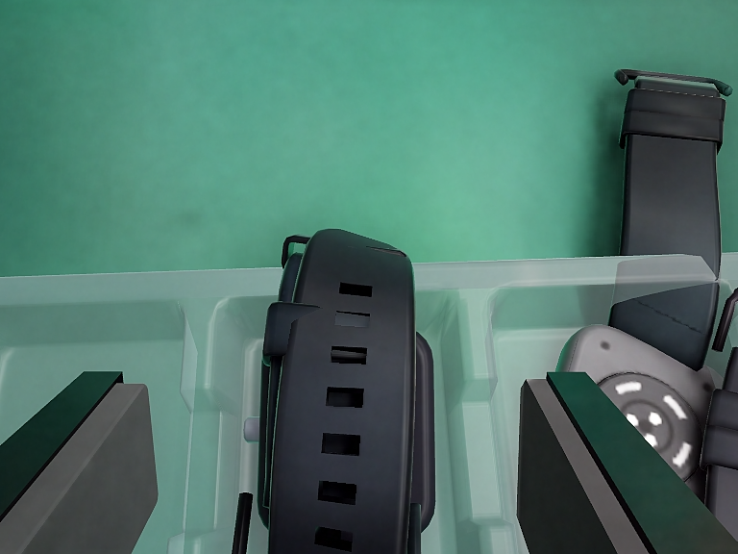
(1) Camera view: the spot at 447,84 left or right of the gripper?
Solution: Right
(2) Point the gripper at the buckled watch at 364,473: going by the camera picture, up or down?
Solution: Down
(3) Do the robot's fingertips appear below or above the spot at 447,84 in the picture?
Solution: Below
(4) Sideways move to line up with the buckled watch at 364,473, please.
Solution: Right by 0.3 cm
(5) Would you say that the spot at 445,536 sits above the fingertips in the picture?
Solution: No
